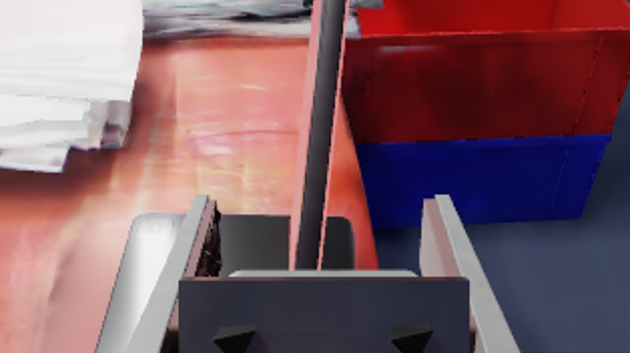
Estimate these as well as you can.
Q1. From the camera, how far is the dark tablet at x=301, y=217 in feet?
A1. I'd say 0.8 feet.

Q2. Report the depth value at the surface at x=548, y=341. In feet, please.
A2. I'd say 4.6 feet.

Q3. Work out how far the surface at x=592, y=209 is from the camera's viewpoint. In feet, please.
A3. The surface at x=592, y=209 sits about 5.6 feet away.

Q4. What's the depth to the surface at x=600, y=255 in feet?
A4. Roughly 5.2 feet from the viewpoint.

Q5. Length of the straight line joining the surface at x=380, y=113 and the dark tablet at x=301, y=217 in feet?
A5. Close to 4.0 feet.

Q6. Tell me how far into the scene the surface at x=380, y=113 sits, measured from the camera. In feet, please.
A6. It's 4.7 feet away.

